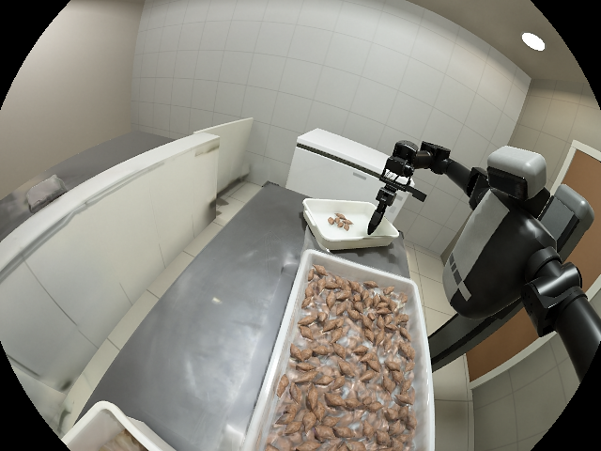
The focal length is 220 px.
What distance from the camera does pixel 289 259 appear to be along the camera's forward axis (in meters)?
0.719

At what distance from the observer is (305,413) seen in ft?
1.107

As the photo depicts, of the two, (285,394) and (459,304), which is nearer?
(285,394)

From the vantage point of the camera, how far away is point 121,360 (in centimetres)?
31.4

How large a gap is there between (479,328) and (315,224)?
72.2 centimetres

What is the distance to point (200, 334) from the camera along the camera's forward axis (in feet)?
1.453

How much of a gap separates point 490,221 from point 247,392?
2.292 feet

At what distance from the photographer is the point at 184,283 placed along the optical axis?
0.537 meters

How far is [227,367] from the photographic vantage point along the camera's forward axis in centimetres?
39.9

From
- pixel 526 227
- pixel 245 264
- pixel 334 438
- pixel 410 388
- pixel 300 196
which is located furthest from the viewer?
pixel 300 196

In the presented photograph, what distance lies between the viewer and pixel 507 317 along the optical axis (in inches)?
18.34

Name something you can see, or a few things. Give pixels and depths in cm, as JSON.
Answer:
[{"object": "large white tray", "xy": [407, 416], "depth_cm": 33.0}]

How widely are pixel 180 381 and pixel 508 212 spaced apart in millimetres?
832

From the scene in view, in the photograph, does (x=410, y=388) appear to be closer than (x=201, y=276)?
Yes

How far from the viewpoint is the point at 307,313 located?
54.3 centimetres

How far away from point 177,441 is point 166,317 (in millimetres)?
299

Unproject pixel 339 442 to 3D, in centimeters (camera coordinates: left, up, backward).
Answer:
(-7.8, -43.3, -28.8)

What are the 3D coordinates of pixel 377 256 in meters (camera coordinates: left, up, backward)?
(-0.308, -0.123, -0.850)
